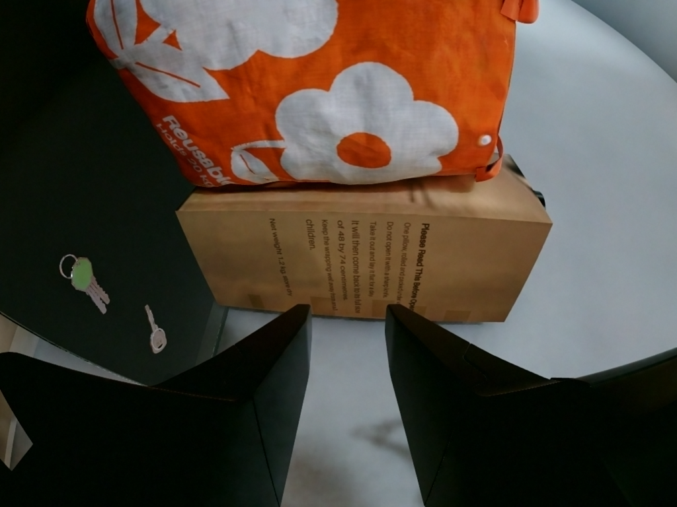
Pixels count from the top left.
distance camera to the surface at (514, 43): 18 cm.
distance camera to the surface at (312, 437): 39 cm.
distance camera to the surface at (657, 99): 83 cm.
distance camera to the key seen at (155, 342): 31 cm.
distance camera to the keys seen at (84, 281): 21 cm.
